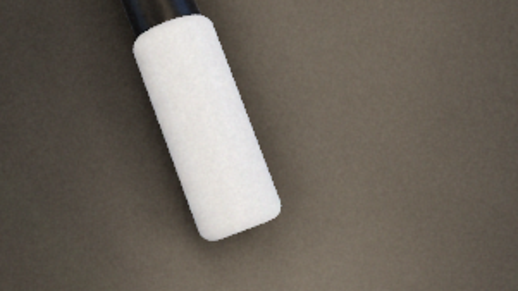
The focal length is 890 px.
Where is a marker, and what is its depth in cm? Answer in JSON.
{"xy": [148, 0], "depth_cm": 18.4}
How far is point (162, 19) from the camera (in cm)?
18.3
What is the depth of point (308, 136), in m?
0.197
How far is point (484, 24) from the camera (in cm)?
20.2
